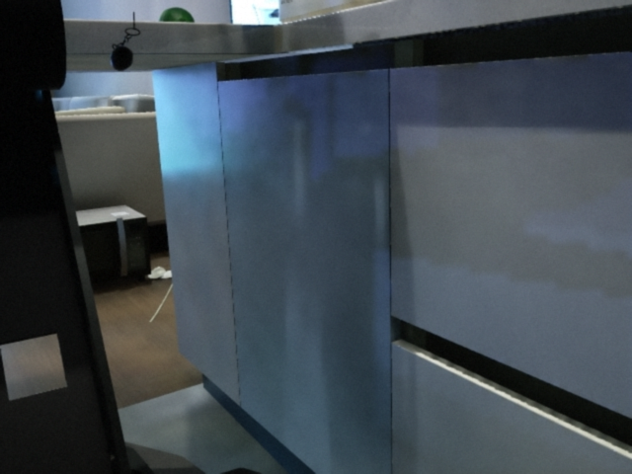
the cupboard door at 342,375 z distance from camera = 91.4 cm
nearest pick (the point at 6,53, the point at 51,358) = The point at 6,53
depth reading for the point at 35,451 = 49.4 cm
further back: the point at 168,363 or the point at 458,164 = The point at 168,363
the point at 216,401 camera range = 152.0 cm
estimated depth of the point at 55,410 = 51.1 cm
